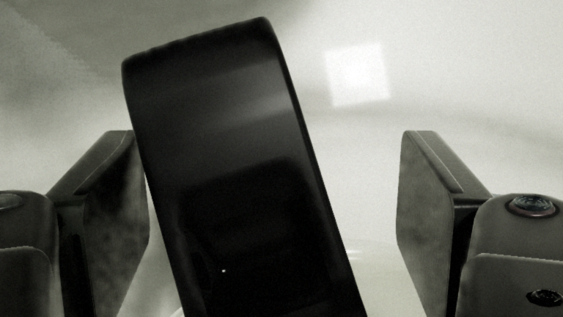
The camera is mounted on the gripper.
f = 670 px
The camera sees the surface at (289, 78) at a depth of 10.4 cm.
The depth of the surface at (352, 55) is 20.8 cm.
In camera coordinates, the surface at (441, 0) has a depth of 20.9 cm.
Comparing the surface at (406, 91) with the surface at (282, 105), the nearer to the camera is the surface at (282, 105).
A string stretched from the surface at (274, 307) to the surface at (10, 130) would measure 13.6 cm.
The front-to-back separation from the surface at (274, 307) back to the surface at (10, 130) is 10.4 cm.
